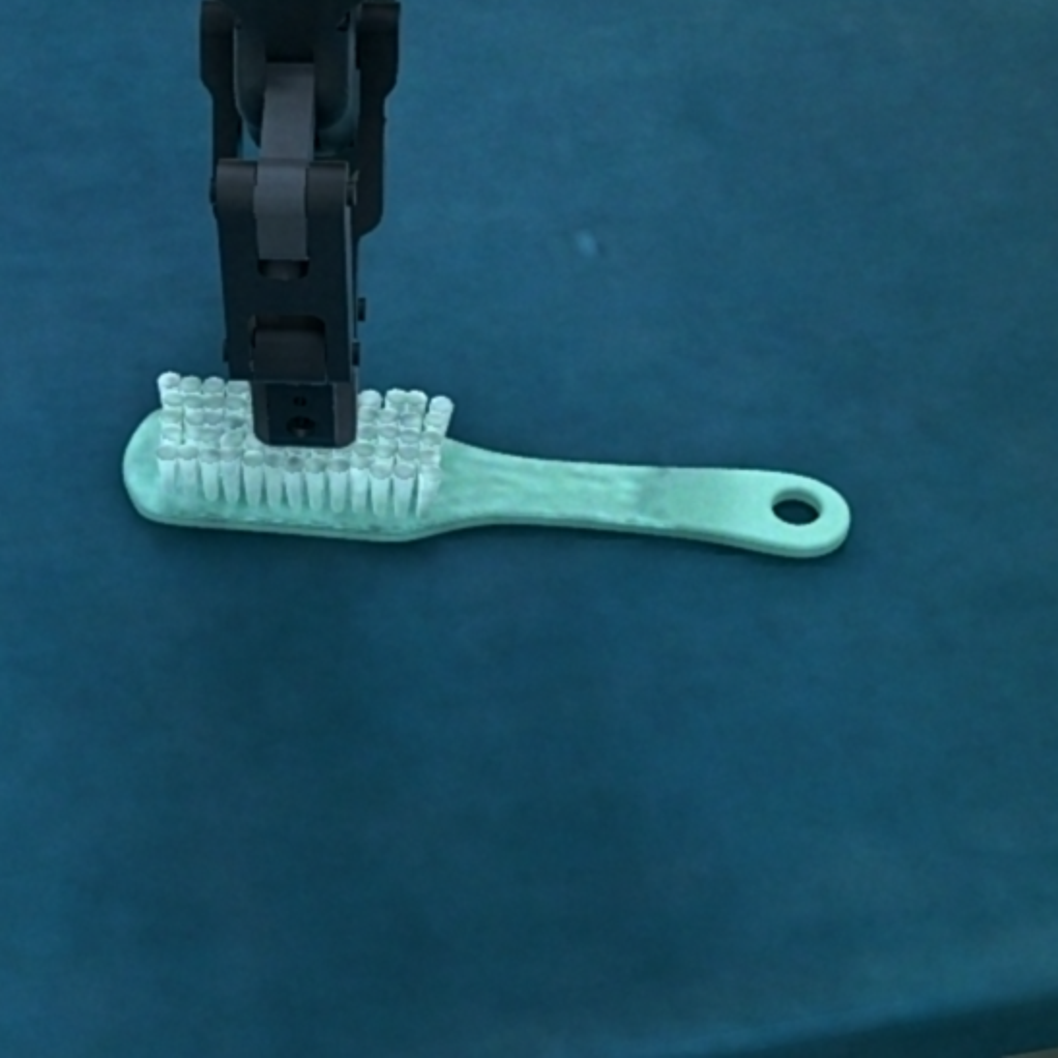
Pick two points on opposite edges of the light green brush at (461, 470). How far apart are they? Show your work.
True size: about 16.1 cm
Edges: (127, 447), (841, 497)
Size in pixels = sqrt((841 - 127)^2 + (497 - 447)^2) = 716 px
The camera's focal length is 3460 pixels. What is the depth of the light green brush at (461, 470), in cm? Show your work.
Depth = focal length * true size / size in pixels = 3460 * 16.1 / 716 = 77.8 cm
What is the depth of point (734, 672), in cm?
74.6
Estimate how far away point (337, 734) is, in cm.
73.6
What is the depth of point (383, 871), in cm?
71.0
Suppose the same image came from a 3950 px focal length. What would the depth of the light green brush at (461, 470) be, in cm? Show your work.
Depth = focal length * true size / size in pixels = 3950 * 16.1 / 716 = 88.8 cm
